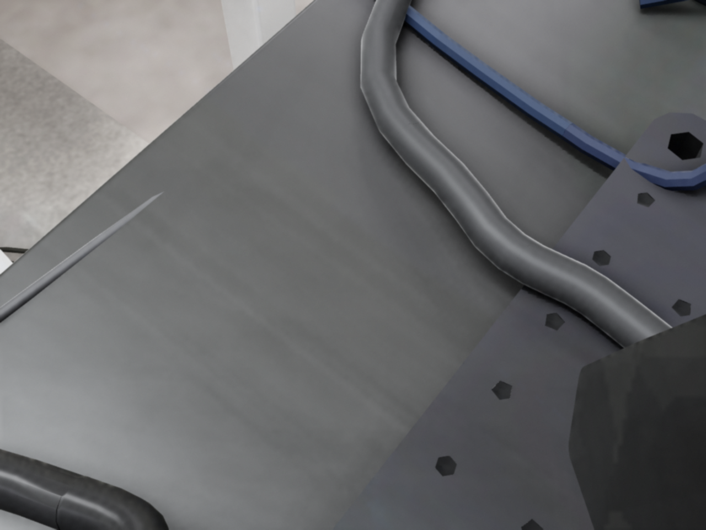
Work out which of the surface at <142, 174> and the surface at <592, 392> is closer to the camera.
The surface at <592, 392>.
Farther one, the surface at <80, 220> or the surface at <85, 116>?
The surface at <85, 116>.
What's the camera depth reading for the surface at <153, 267> (centimetres)?
24.9 centimeters.
Tell me how far into the scene the surface at <137, 287> sits, measured from the camera. Measure in centimetres.
24.6 centimeters.
Now find how far the surface at <142, 174> is from the surface at <247, 80>. Measure in centimetres.
5.0 centimeters.
What depth does the camera see the surface at <247, 80> at (centimetres)?
28.5 centimeters.
Judging from the image, how far is the surface at <153, 267> from the surface at <85, 116> (centimetres)?
105.2 centimeters.
Using depth, how far is the surface at <80, 220> from the surface at <137, 287> (centimetres)?
3.2 centimeters.
